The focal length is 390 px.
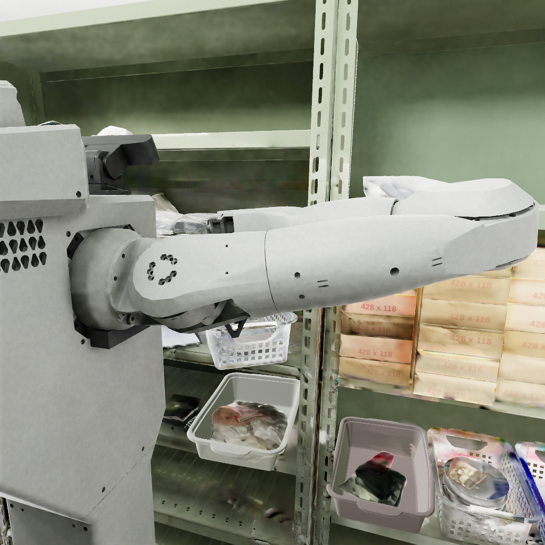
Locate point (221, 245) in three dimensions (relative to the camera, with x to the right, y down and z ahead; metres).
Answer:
(-0.066, -0.035, 0.510)

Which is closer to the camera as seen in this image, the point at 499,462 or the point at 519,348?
the point at 519,348

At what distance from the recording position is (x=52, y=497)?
52.5 cm

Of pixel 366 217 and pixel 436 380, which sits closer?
pixel 366 217

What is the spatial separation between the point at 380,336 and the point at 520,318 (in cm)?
25.5

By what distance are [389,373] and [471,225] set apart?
0.453 m

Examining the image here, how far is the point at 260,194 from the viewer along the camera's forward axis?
3.923 ft

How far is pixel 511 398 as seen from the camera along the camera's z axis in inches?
29.72

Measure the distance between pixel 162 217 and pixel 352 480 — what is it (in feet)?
2.724

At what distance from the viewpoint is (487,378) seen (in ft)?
2.439

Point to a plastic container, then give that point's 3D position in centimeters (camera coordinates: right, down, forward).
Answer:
[516, 527], at (51.2, 53.6, 82.7)

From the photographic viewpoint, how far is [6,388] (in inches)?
17.69

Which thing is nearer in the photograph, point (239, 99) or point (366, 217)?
point (366, 217)

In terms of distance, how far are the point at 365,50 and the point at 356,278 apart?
2.713ft

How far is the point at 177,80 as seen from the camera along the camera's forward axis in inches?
47.06

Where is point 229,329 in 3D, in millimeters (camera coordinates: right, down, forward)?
(-88, 117, 808)

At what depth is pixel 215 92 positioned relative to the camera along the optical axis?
1.169 meters

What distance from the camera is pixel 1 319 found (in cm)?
43.7
